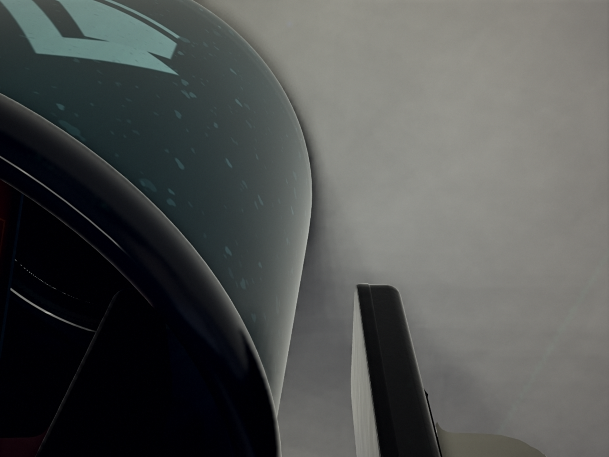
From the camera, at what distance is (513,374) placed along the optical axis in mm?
175

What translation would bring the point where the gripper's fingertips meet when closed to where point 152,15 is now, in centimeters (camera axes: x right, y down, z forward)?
(-1.9, -5.3, 0.9)

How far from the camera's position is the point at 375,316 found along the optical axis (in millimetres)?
82

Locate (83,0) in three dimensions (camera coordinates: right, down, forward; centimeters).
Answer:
(-3.5, -3.6, 9.8)

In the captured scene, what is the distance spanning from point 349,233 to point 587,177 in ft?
0.19

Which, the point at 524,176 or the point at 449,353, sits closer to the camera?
the point at 524,176

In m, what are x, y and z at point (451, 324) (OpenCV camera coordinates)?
(0.040, 0.026, 0.169)

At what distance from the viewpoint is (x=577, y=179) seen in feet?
0.48

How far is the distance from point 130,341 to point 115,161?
0.03 meters

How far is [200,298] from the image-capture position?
6.1cm

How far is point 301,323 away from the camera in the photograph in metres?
0.17

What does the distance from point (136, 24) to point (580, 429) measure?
16.3cm

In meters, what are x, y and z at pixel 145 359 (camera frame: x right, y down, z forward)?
(-0.021, 0.018, 0.084)

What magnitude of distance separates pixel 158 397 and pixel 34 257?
0.270 ft

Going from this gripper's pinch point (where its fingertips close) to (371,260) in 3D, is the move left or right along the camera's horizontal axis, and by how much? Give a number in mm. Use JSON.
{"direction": "right", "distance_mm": 24}

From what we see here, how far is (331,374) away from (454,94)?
86mm

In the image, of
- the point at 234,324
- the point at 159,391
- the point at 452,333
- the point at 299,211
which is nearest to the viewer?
the point at 234,324

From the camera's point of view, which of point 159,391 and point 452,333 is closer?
point 159,391

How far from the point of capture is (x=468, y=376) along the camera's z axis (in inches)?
6.94

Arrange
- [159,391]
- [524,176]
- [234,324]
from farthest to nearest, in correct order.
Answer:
[524,176] > [159,391] > [234,324]

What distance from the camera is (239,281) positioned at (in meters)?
0.07

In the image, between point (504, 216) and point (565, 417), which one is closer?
point (504, 216)

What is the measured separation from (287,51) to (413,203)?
0.156 ft

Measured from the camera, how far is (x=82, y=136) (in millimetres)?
64

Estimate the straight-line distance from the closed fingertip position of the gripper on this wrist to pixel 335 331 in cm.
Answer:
7.8

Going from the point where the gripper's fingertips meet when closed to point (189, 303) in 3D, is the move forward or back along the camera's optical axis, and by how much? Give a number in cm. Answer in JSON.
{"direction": "back", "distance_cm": 3.7}

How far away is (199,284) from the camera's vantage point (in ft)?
0.20
